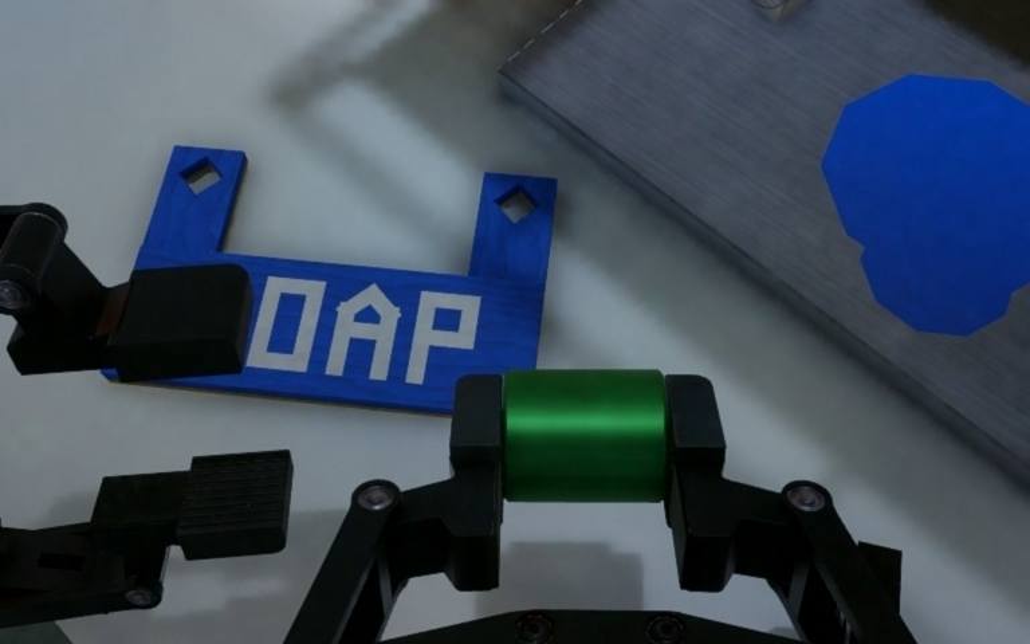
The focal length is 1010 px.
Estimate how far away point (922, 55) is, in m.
0.338
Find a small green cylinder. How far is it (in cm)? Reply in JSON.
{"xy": [555, 430], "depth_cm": 16.1}
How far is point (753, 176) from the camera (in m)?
0.319
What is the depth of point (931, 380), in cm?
28.8
